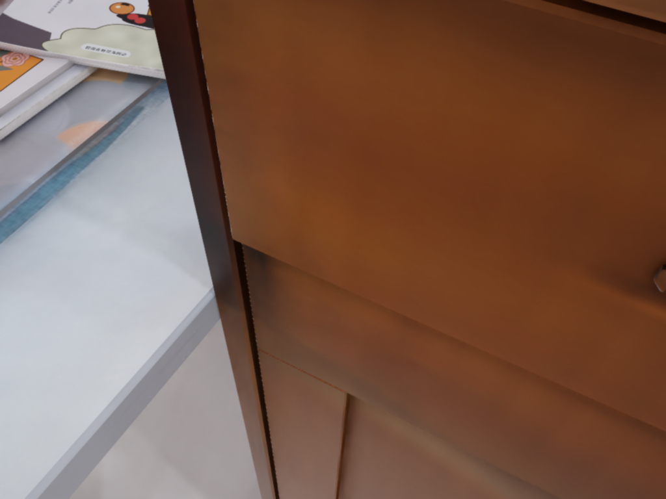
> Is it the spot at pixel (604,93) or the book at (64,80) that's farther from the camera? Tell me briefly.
Probably the book at (64,80).
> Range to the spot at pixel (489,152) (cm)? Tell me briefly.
Maybe 16.5 centimeters.
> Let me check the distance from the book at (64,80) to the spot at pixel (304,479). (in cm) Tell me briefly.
36.1 centimeters or so.
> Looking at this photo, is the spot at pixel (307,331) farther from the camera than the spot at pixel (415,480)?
no
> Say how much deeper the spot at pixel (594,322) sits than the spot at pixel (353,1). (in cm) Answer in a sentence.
That's about 4.1 centimeters.
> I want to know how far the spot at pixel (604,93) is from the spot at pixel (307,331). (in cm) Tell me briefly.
Somewhere around 20.2 centimeters.
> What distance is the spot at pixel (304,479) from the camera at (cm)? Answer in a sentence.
It's 50.4 centimeters away.
